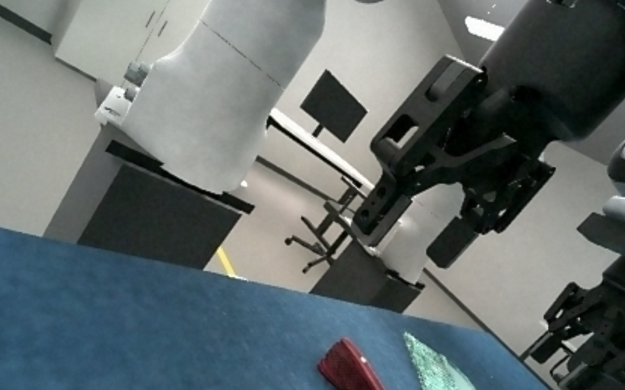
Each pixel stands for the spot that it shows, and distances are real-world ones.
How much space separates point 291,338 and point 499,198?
18.2cm

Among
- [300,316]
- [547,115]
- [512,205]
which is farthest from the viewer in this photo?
[300,316]

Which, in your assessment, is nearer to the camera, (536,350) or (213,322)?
(213,322)

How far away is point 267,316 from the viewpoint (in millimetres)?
274

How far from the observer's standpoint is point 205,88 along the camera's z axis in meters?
0.392

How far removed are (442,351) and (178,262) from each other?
38.5 centimetres

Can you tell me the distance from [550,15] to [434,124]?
0.078 metres

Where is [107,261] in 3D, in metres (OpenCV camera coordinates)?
(-0.122, 0.043, 0.221)

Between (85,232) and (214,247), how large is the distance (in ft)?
0.446

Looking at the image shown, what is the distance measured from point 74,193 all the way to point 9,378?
374 mm

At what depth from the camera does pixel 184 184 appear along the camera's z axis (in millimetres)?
412

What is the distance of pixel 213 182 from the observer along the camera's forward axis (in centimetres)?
42.0

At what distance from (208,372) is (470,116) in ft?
0.653

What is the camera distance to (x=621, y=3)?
0.548 ft

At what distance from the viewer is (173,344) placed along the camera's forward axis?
0.192 meters

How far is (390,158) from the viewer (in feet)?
0.586

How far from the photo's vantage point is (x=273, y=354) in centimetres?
23.5

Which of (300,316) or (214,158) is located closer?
(300,316)

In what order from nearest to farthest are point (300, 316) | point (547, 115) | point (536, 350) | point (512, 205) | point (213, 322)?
point (547, 115), point (213, 322), point (512, 205), point (300, 316), point (536, 350)

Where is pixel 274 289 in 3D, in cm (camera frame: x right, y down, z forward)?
(-3.3, 9.1, 32.3)

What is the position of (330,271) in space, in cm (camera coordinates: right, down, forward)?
(4.5, 18.2, 79.2)

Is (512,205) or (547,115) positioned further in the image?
(512,205)

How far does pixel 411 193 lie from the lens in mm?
192
